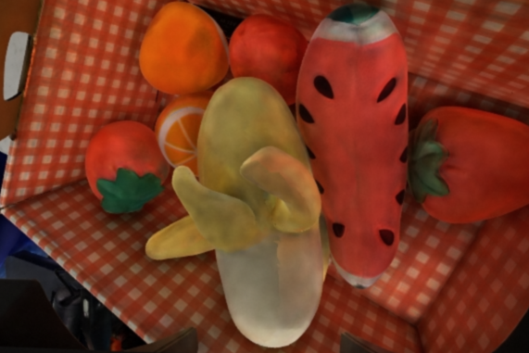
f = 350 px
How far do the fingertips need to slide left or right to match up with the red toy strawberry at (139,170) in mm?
It comes to 72 mm left.
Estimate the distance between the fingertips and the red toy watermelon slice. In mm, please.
About 84 mm from the red toy watermelon slice.
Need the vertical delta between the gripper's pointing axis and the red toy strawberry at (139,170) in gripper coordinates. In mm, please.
Offset is 42 mm up.
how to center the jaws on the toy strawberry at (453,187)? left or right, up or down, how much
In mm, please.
I'd say 77 mm right and 57 mm up.
